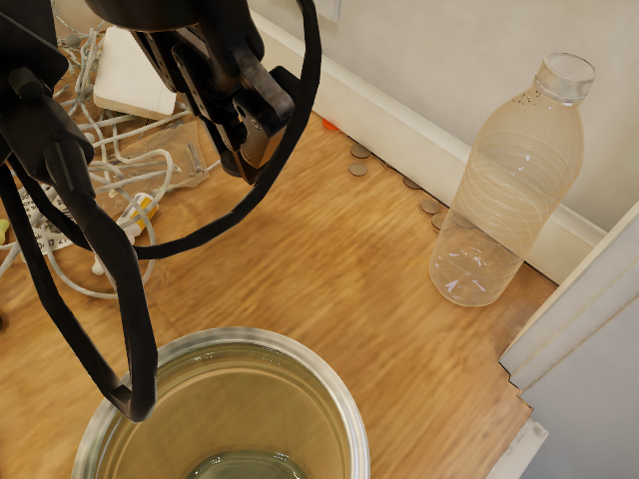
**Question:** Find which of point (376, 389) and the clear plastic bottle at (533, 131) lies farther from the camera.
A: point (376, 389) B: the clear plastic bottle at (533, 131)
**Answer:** A

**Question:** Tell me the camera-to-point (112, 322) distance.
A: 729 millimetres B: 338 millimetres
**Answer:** B

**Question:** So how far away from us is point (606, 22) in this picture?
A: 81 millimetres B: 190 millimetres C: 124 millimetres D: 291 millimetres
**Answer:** D

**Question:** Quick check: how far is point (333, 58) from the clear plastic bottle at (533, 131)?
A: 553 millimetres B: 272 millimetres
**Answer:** B

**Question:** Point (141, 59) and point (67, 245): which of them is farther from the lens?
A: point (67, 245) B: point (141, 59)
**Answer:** B

